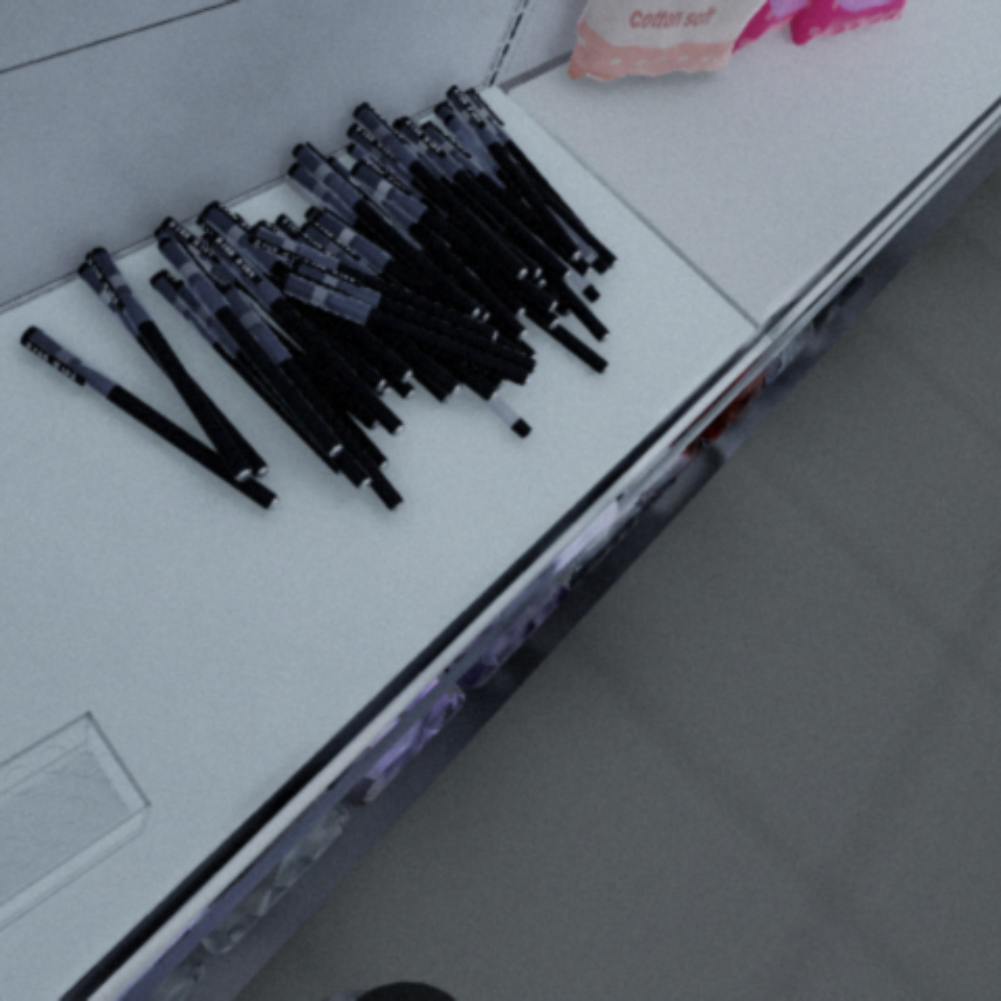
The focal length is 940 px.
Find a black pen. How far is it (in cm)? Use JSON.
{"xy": [313, 167], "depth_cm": 56.3}
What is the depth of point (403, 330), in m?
0.528
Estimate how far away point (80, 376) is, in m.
0.464
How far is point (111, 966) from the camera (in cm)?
36.8
